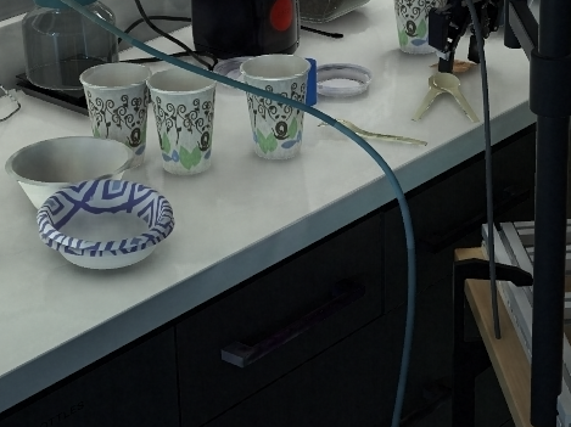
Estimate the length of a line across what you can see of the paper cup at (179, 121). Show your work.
Actual size ≈ 7.2 cm
Endpoints: (157, 126), (214, 114)
Size in pixels = sqrt((214 - 157)^2 + (126 - 114)^2) = 58 px
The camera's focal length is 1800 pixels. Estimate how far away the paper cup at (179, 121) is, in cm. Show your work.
Depth = focal length * actual size / size in pixels = 1800 * 7.2 / 58 = 223.4 cm
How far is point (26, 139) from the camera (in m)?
2.340
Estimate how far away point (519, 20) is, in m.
1.861
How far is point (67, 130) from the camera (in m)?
2.365
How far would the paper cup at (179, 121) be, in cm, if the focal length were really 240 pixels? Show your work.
Depth = focal length * actual size / size in pixels = 240 * 7.2 / 58 = 29.8 cm
